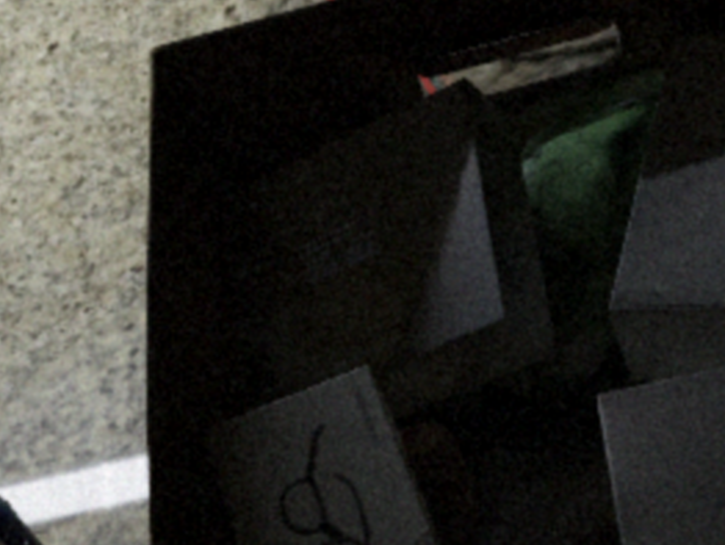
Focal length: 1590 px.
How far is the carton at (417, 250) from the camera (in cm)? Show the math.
True size ≈ 14.5 cm
Edge pixels: (233, 285), (533, 229)
Size in the image = sqrt((533 - 233)^2 + (285 - 229)^2) = 305 px
Distance from the camera = focal length * true size / size in the image = 1590 * 14.5 / 305 = 75.6 cm
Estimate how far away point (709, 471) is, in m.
0.571
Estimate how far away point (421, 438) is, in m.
0.680
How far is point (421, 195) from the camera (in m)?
0.700
